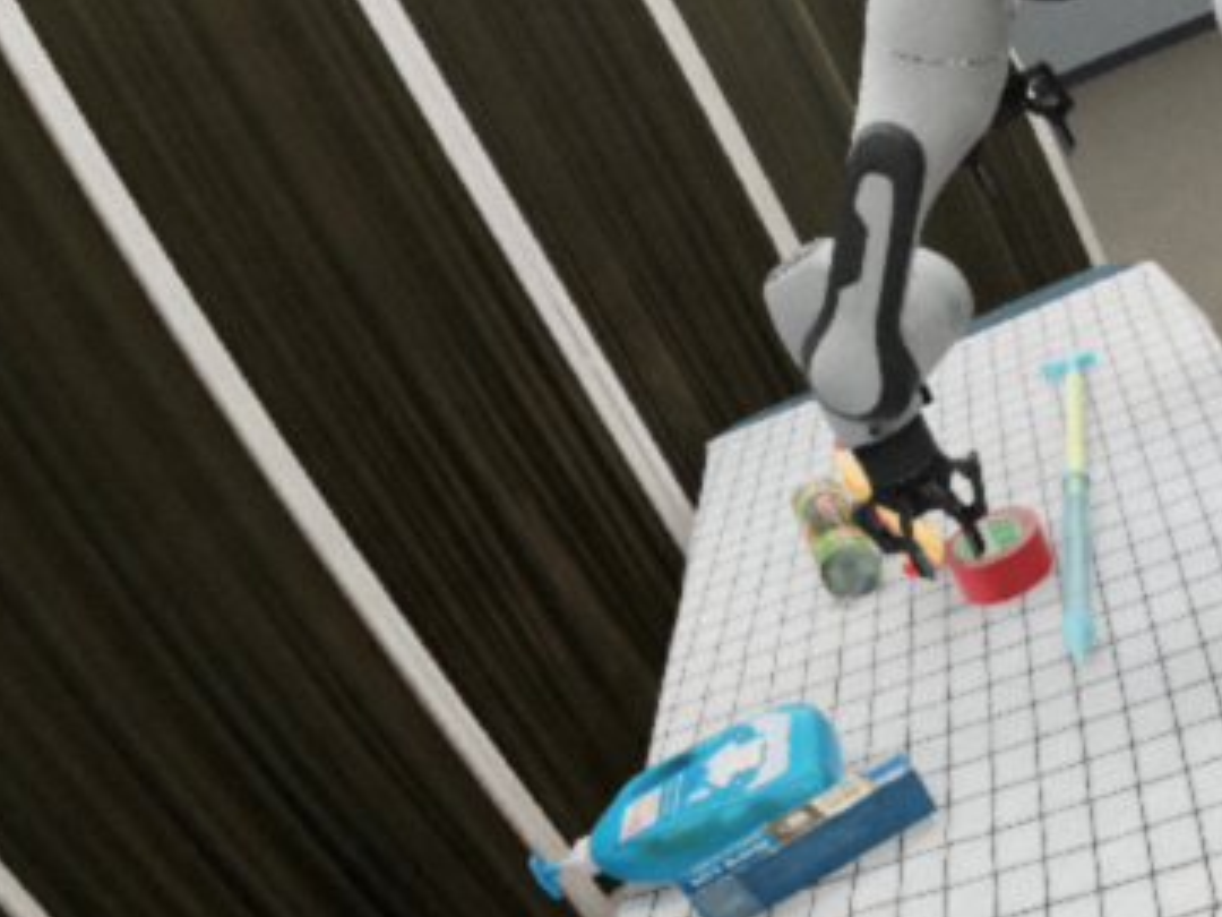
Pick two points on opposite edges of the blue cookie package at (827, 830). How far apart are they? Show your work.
Real span ≈ 20.1 cm
Endpoints: (696, 907), (919, 778)
Span in the image = √((919 − 696)² + (907 − 778)²) = 258 px
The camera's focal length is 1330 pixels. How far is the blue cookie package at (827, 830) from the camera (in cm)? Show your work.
Distance = focal length × real span / span in the image = 1330 × 20.1 / 258 = 103.6 cm
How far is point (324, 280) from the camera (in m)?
1.696
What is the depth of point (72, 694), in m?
0.995
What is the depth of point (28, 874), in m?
0.929
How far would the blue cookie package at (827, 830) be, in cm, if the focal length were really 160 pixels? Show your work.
Distance = focal length × real span / span in the image = 160 × 20.1 / 258 = 12.5 cm
